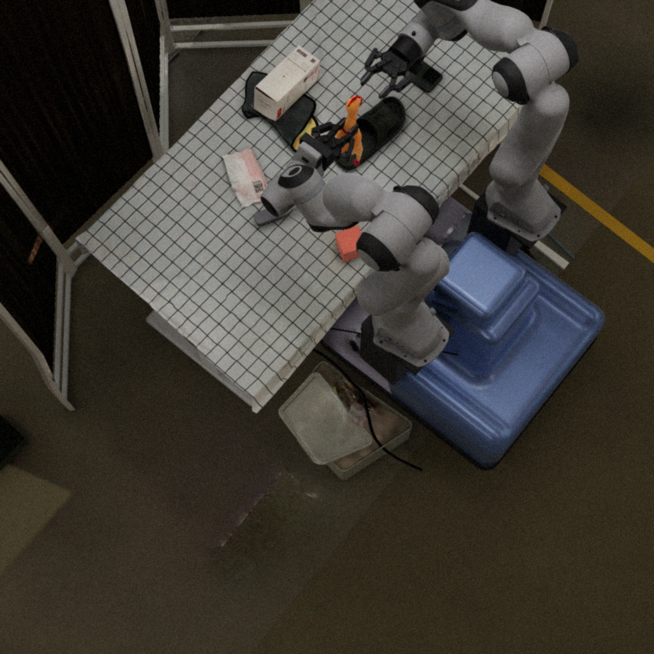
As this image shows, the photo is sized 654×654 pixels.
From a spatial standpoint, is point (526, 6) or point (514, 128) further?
point (526, 6)

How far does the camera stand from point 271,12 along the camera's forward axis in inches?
167.10

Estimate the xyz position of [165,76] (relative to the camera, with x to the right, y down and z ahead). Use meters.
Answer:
(-0.590, -0.916, 4.399)

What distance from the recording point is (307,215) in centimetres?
304.5

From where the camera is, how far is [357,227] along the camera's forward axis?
11.136 feet

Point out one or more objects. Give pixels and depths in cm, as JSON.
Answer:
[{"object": "pale plastic container", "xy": [314, 433], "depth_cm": 385.8}, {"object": "white box", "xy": [303, 73], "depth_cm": 350.6}]

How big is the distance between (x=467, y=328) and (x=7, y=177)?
140.2 centimetres

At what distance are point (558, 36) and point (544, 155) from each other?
0.384 meters

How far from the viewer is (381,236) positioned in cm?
268.8

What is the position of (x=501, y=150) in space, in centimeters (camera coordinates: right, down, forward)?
(45.2, -45.6, 310.4)

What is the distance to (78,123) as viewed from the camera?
3566 mm

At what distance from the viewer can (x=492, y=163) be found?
3127 millimetres

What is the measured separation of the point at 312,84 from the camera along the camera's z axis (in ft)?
11.825

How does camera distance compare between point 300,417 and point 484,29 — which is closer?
point 484,29

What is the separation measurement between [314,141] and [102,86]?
0.776 m

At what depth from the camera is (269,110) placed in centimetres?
351.6

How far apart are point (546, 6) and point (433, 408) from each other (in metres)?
1.496

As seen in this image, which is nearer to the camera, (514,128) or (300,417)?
(514,128)
